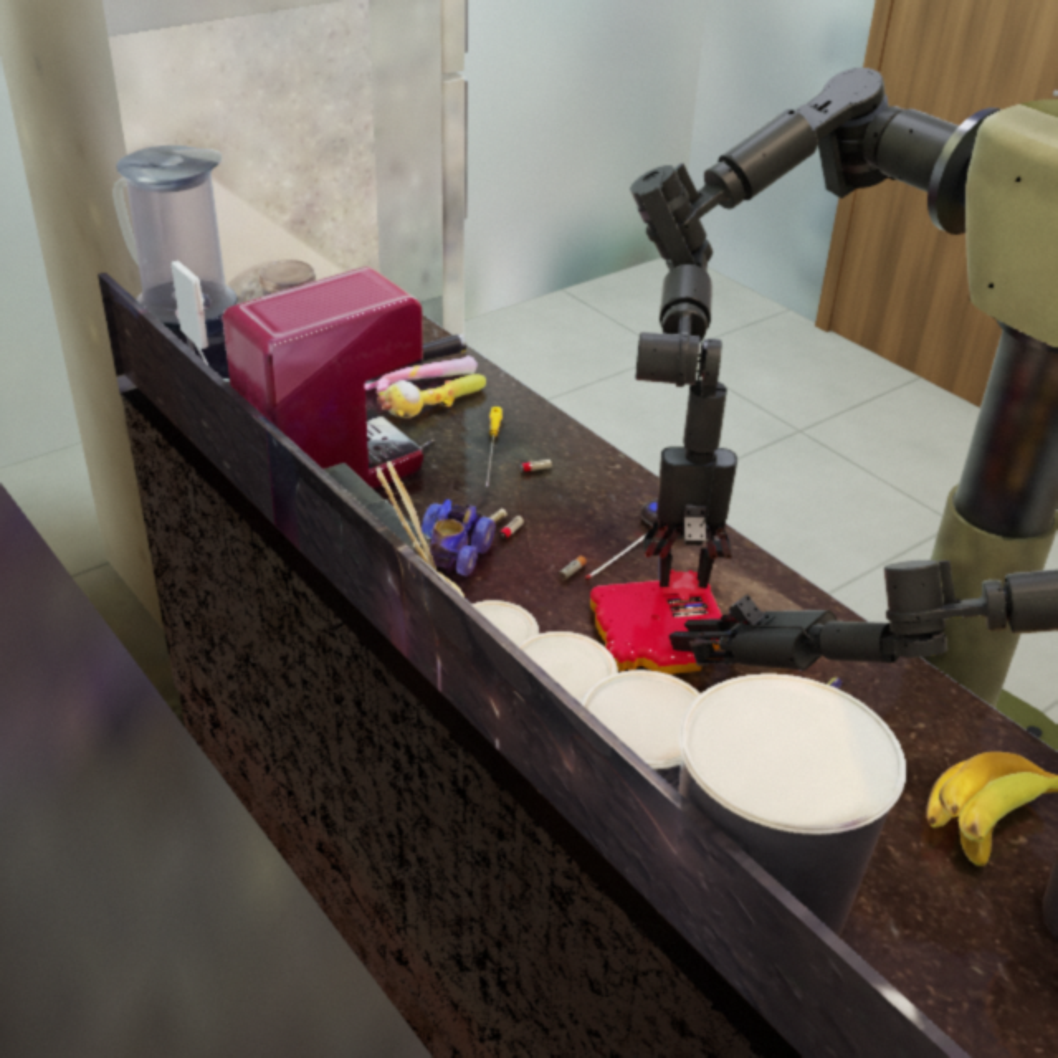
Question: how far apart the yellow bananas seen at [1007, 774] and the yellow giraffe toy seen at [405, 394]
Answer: 113 cm

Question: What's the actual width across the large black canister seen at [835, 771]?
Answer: 22 cm

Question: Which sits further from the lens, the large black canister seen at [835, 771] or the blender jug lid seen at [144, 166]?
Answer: The blender jug lid

